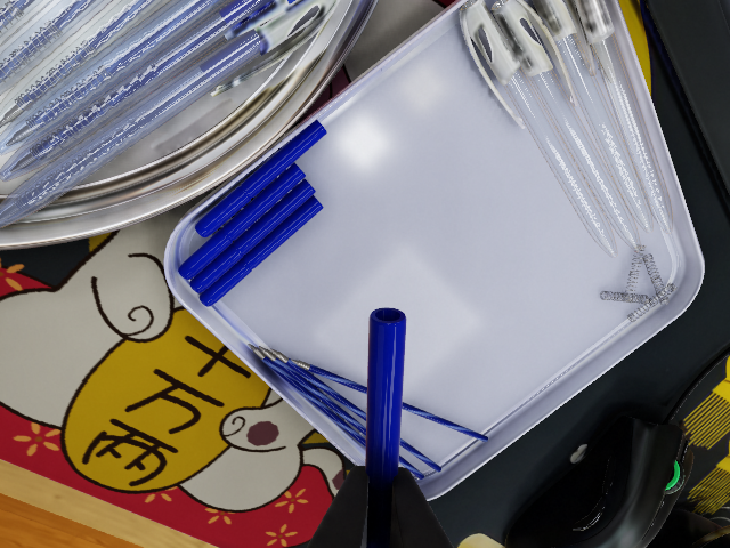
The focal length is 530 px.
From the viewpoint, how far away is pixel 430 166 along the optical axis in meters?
0.201

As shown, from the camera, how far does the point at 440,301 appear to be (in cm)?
22.8

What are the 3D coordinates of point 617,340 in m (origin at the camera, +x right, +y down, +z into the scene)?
(0.126, 0.033, 0.265)

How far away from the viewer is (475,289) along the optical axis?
0.231m

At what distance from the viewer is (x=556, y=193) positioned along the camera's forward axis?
22.3 cm

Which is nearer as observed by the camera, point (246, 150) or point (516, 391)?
point (246, 150)

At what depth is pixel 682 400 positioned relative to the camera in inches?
11.74

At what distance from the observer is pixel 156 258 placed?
0.189 m

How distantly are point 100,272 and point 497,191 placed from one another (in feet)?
0.500

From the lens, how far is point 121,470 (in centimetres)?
22.0

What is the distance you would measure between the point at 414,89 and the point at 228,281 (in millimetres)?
95

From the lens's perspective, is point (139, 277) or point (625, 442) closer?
point (139, 277)

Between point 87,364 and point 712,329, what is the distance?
0.309 meters

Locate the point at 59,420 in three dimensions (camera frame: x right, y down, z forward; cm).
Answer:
(-11.7, 5.6, 20.3)

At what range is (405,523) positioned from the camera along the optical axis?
0.260ft

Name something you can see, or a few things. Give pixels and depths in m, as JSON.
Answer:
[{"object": "blue ink refill", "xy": [292, 372], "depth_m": 0.217}, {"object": "blue cylinder", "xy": [232, 252], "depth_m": 0.186}, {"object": "empty pen barrel", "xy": [567, 37], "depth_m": 0.187}, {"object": "black mouse", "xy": [615, 490], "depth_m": 0.277}, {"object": "clear pen barrel", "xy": [480, 15], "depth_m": 0.175}]

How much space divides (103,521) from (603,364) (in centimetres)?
24.2

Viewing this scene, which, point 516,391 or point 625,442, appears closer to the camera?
point 516,391
